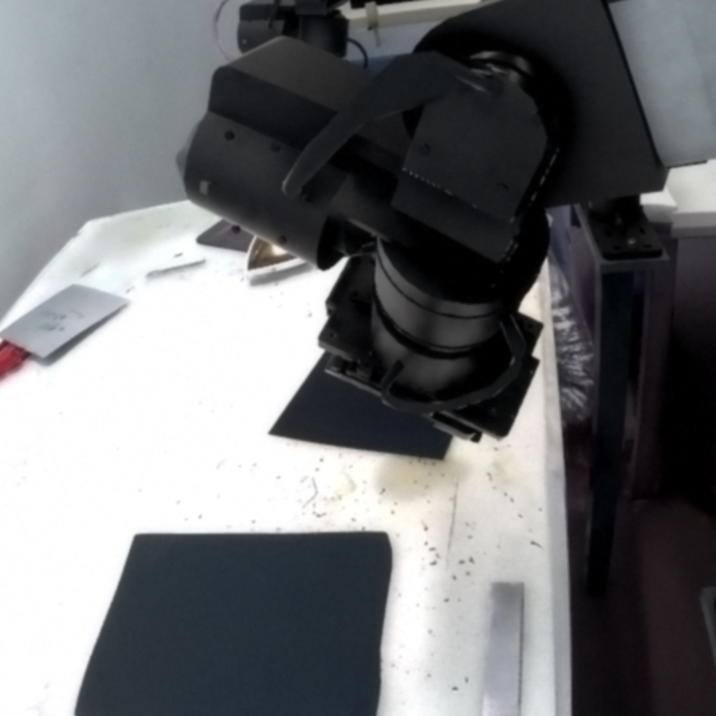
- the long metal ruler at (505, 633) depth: 42 centimeters
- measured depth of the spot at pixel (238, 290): 83 centimeters
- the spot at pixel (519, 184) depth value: 17 centimeters
